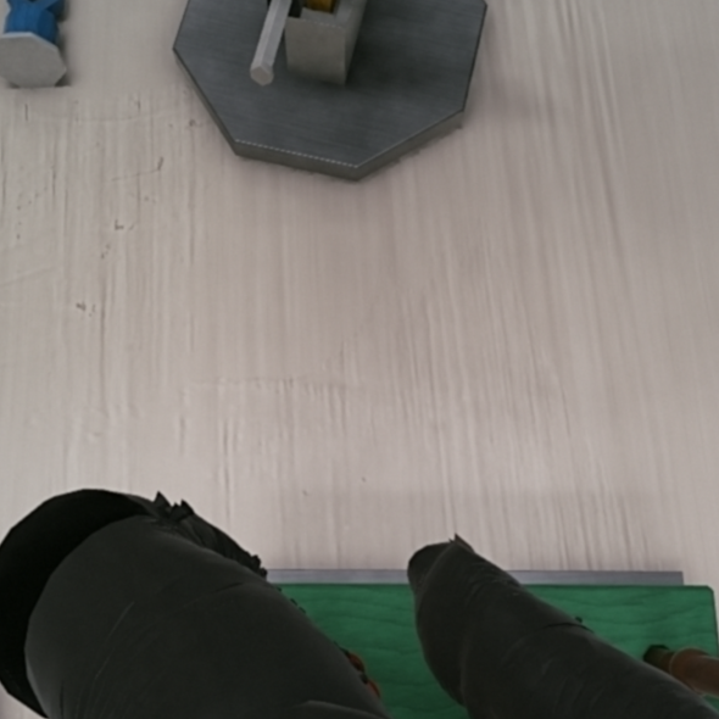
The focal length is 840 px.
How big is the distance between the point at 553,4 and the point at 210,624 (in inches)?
15.85

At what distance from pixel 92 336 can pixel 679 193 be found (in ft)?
0.879

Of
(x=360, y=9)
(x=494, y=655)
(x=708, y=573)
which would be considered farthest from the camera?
(x=360, y=9)

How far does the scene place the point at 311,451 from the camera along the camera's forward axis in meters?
0.346

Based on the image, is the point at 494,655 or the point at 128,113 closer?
the point at 494,655

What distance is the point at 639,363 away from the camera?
1.183ft

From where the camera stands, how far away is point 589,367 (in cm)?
35.9

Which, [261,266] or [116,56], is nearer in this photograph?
[261,266]

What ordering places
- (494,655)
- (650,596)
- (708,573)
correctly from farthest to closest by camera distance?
(708,573)
(650,596)
(494,655)

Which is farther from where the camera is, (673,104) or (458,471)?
(673,104)

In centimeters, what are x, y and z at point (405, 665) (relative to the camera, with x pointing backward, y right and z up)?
(-28.5, 1.5, -10.3)

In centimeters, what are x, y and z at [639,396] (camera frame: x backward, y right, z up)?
(-35.7, 11.7, -1.6)

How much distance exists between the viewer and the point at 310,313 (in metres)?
0.361

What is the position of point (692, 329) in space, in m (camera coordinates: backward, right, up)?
(-0.365, 0.143, 0.013)

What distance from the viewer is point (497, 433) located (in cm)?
35.1

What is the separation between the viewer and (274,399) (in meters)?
0.351

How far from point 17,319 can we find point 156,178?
88mm

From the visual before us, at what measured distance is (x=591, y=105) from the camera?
15.40 inches

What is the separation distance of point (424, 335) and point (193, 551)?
0.286 metres

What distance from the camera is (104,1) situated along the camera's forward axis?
397mm

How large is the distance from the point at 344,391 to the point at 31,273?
0.483 feet

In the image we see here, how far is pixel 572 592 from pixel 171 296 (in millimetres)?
201

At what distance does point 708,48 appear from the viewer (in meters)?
0.401
